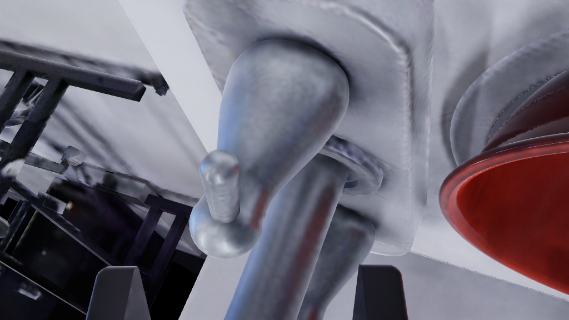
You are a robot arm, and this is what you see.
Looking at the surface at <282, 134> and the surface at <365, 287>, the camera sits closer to the surface at <365, 287>.
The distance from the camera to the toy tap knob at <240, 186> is 15 centimetres.
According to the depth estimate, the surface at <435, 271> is 31 centimetres from the camera.
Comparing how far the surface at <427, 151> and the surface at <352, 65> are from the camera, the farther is the surface at <427, 151>.
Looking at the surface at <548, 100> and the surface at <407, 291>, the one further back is the surface at <407, 291>.
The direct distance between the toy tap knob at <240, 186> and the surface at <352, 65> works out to 4 centimetres.
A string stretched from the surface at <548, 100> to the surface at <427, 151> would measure 6 centimetres.
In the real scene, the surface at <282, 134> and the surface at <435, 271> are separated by 19 centimetres, point to point.
